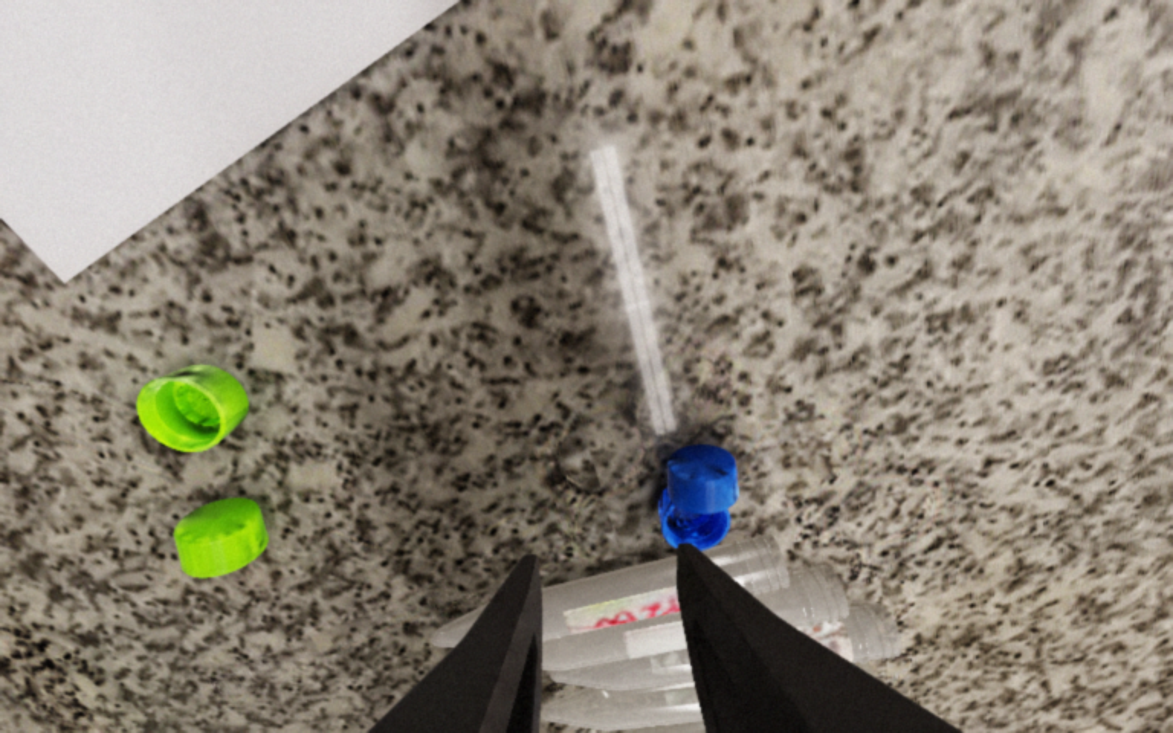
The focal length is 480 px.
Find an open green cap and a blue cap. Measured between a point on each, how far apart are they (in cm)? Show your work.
Open green cap: pixel (194, 403), depth ~ 13.7 cm
Blue cap: pixel (695, 492), depth ~ 13.1 cm
Offset across the image ~ 14.4 cm
Depth offset = 13.7 - 13.1 = 0.6 cm
Straight-line distance = sqrt(offset across the image**2 + depth offset**2) = sqrt(14.4**2 + 0.6**2) = 14.4 cm
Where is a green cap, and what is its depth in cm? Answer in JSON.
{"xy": [216, 532], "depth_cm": 13.4}
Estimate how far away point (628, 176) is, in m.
0.122
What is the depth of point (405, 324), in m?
0.133
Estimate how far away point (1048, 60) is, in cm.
11.6
